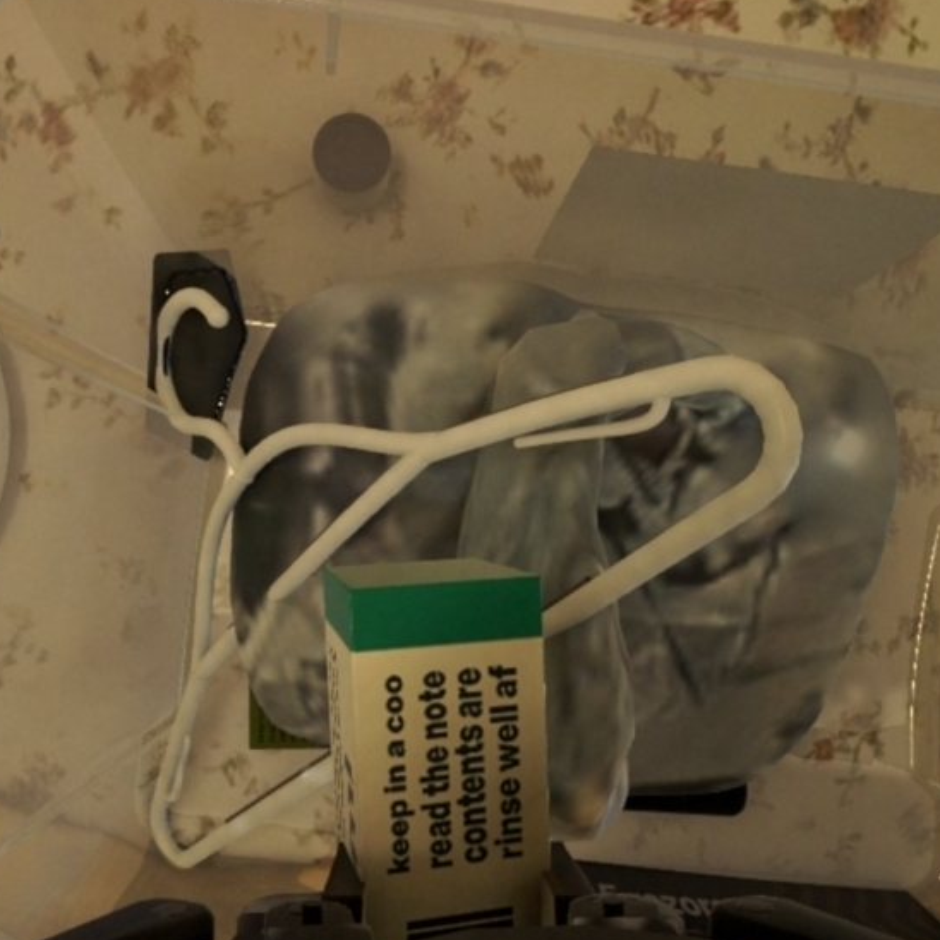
[request] Are the gripper fingertips closer than 8 centimeters to the white plastic hanger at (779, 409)? (Y/N)
[reply] N
